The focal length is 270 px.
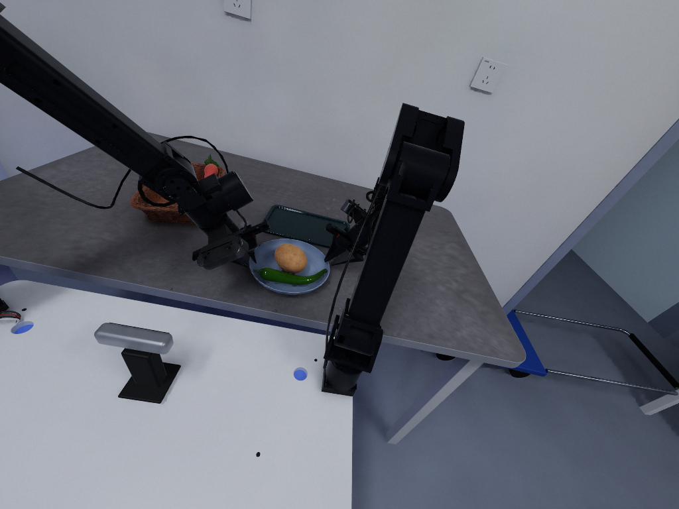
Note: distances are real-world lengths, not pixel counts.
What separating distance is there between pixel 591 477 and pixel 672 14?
5.809 ft

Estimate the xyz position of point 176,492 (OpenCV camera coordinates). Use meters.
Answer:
(-0.204, 0.297, 0.334)

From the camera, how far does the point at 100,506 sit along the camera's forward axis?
31.2 cm

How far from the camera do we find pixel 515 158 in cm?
109.0

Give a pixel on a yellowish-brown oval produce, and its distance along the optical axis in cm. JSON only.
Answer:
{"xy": [286, 258], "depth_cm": 62.9}

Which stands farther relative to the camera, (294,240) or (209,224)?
(294,240)

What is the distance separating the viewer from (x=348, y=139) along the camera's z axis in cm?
108.9

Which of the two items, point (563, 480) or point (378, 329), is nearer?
point (378, 329)

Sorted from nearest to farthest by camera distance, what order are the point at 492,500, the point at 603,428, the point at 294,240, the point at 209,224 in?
the point at 209,224
the point at 294,240
the point at 492,500
the point at 603,428

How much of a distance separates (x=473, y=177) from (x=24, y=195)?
1454mm

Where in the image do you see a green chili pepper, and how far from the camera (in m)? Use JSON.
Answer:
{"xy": [280, 278], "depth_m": 0.618}

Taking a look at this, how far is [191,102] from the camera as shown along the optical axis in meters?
1.046

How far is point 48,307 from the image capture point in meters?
0.472

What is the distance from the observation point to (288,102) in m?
1.023

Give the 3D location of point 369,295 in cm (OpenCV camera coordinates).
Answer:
(4.3, 6.0, 39.0)

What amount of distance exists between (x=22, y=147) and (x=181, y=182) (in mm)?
1462

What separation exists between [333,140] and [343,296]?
71.8 cm

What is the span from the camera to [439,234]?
40.24 inches

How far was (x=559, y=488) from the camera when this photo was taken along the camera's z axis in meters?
1.137
